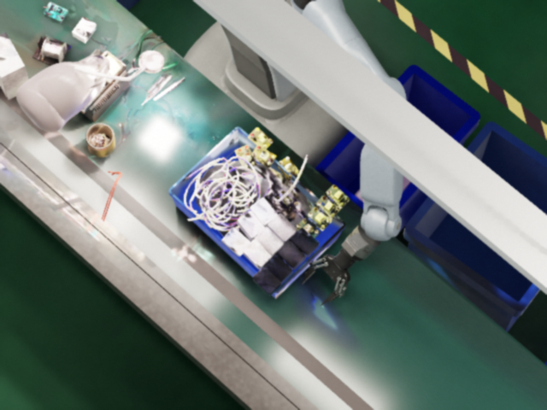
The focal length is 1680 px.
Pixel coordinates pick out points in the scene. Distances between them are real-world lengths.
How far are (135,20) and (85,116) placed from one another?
332 mm

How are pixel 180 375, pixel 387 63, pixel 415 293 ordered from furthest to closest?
pixel 387 63 > pixel 180 375 > pixel 415 293

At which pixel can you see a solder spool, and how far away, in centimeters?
[48,45], 471.6 centimeters

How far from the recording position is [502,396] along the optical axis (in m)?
4.433

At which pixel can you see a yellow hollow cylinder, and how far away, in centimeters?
[105,145], 464.1 centimeters

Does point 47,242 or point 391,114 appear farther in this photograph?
point 47,242

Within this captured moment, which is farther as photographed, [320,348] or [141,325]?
[141,325]

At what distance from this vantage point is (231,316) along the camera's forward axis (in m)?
4.501

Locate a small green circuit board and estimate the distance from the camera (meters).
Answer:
[54,8], 4.804 meters

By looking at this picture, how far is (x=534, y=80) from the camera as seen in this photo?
5567 millimetres

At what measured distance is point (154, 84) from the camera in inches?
186.73

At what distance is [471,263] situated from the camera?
532.5 centimetres

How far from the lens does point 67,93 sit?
14.592 feet

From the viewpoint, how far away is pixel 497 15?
222.56 inches

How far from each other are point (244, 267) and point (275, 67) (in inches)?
44.13

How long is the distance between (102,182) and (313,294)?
2.175 ft

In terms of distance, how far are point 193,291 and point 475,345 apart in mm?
769

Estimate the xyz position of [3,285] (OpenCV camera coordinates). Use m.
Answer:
(-0.847, 0.254, 5.278)

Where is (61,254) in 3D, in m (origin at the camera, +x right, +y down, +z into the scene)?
(-0.670, 0.156, 5.320)

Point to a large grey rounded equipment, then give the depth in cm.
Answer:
[59,90], 444.5 cm

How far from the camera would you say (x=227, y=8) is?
11.585ft
